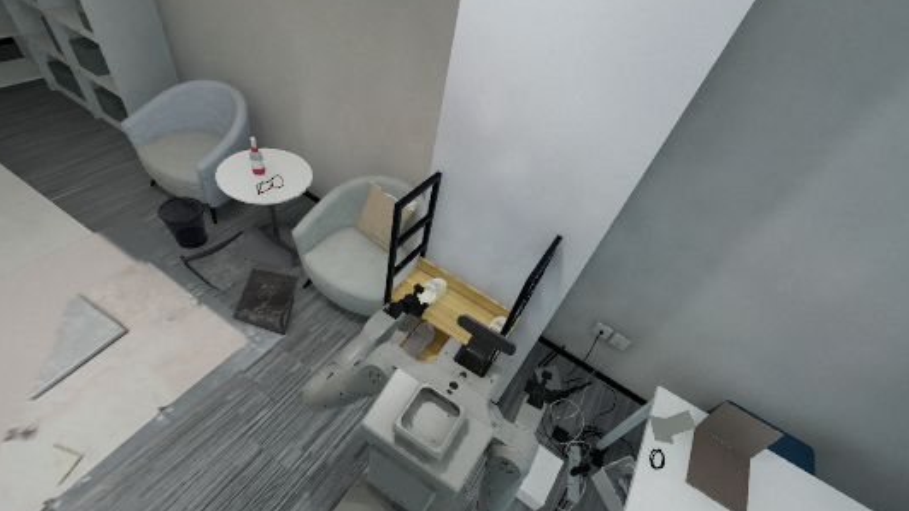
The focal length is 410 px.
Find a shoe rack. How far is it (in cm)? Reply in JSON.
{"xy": [450, 301], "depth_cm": 201.3}
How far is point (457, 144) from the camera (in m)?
1.591
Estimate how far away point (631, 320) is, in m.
2.481
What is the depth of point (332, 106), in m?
2.804
